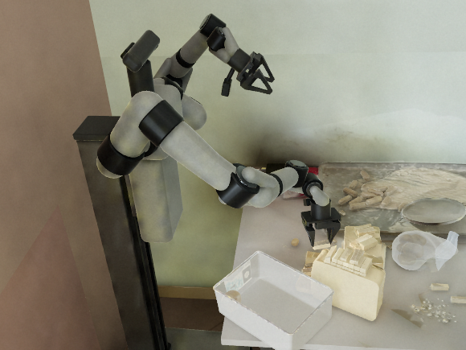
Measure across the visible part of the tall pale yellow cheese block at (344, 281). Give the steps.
True span ≈ 19.7 cm
Edges: (311, 268), (382, 296)
Span in the image = √((382 − 311)² + (296 − 268)²) = 76 px
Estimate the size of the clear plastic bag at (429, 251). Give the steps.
True span ≈ 18.2 cm
Edges: (392, 250), (457, 252)
Span in the image = √((457 − 392)² + (252 − 250)²) = 65 px
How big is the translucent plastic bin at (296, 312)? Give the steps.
True span ≈ 28.2 cm
Edges: (231, 272), (319, 329)
Span in the image = √((319 − 231)² + (329 − 272)²) = 105 px
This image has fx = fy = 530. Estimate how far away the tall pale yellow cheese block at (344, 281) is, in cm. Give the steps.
Distance = focal length × true span ÷ span in the image = 530 × 19.7 ÷ 76 = 137.4 cm
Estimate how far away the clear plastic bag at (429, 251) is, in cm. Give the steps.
Distance = focal length × true span ÷ span in the image = 530 × 18.2 ÷ 65 = 148.4 cm
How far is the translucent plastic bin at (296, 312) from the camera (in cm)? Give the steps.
Distance = focal length × true span ÷ span in the image = 530 × 28.2 ÷ 105 = 142.3 cm
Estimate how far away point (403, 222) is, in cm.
171.8
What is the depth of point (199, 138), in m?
1.153
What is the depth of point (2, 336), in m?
1.299
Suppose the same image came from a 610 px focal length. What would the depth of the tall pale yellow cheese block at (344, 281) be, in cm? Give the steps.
Distance = focal length × true span ÷ span in the image = 610 × 19.7 ÷ 76 = 158.1 cm
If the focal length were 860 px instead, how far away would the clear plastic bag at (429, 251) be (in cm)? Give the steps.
Distance = focal length × true span ÷ span in the image = 860 × 18.2 ÷ 65 = 240.8 cm
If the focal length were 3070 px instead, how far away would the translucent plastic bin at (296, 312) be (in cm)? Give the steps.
Distance = focal length × true span ÷ span in the image = 3070 × 28.2 ÷ 105 = 824.5 cm
